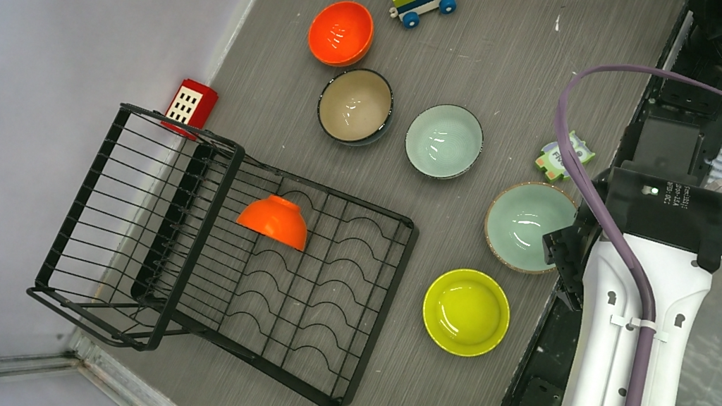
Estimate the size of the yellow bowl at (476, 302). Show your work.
Real span: about 11.2 cm
Edge pixels: (466, 269), (466, 355)
Span in pixels = 355 - 269 = 86 px
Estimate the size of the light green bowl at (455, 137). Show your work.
Real span: about 11.3 cm
Edge pixels: (404, 141), (483, 141)
Span in pixels = 483 - 404 = 79 px
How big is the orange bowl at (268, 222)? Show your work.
Real span: about 9.3 cm
Edge pixels: (249, 205), (306, 231)
Span in pixels = sqrt((306 - 249)^2 + (231 - 205)^2) = 63 px
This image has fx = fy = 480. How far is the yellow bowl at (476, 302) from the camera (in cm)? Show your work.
Depth = focal length * real span / span in pixels = 480 * 11.2 / 86 = 62.5 cm
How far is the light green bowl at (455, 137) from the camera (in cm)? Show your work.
Depth = focal length * real span / span in pixels = 480 * 11.3 / 79 = 68.7 cm
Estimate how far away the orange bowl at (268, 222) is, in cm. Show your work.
Depth = focal length * real span / span in pixels = 480 * 9.3 / 63 = 70.9 cm
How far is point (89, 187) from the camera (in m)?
0.614
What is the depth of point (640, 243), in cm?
29.0
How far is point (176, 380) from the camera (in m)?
0.803
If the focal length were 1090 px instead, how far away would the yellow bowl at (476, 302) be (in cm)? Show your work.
Depth = focal length * real span / span in pixels = 1090 * 11.2 / 86 = 142.0 cm
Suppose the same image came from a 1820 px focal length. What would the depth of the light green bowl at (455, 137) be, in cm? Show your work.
Depth = focal length * real span / span in pixels = 1820 * 11.3 / 79 = 260.3 cm
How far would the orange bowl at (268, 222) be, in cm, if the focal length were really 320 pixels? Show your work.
Depth = focal length * real span / span in pixels = 320 * 9.3 / 63 = 47.2 cm
